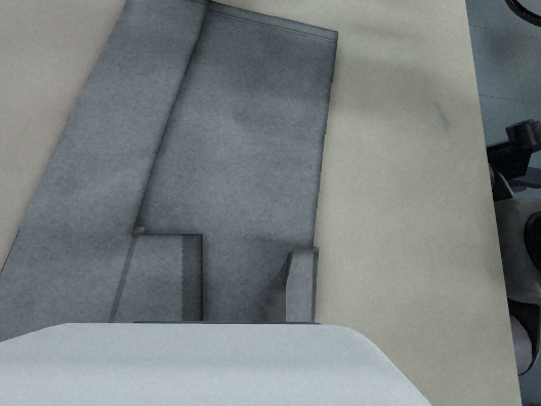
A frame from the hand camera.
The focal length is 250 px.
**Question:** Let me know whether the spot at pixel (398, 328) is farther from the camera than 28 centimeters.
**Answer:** No

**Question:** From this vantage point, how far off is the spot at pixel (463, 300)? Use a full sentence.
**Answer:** Seen from the camera, the spot at pixel (463, 300) lies at a depth of 21.6 centimeters.

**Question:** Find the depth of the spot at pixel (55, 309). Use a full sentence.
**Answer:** From where the picture was taken, the spot at pixel (55, 309) is about 19.1 centimeters away.

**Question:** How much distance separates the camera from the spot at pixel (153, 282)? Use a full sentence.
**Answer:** From the viewpoint of this photo, the spot at pixel (153, 282) is 19.9 centimeters away.

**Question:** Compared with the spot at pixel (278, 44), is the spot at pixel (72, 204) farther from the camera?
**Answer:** No

